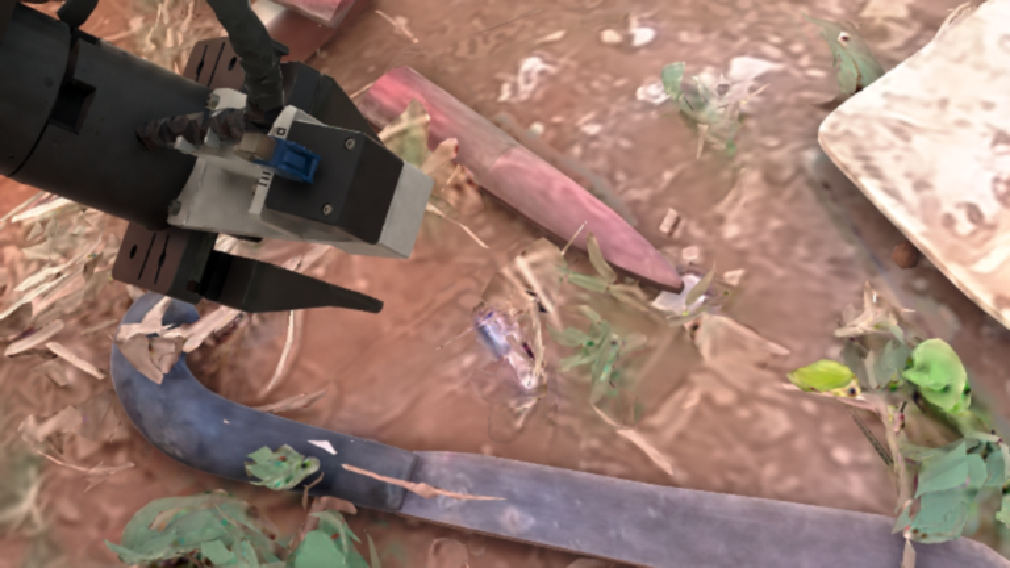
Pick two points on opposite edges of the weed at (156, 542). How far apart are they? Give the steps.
Physical span ≈ 4.8 cm
Edge pixels: (110, 550), (224, 532)
Apparent span = √((224 - 110)² + (550 - 532)²) = 115 px
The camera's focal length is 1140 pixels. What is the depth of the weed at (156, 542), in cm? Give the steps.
Distance = focal length × physical span / apparent span = 1140 × 4.8 / 115 = 47.6 cm
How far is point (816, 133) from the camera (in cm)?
59.9
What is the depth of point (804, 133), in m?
0.599
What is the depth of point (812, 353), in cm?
55.0
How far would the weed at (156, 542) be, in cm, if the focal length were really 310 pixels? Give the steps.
Distance = focal length × physical span / apparent span = 310 × 4.8 / 115 = 12.9 cm
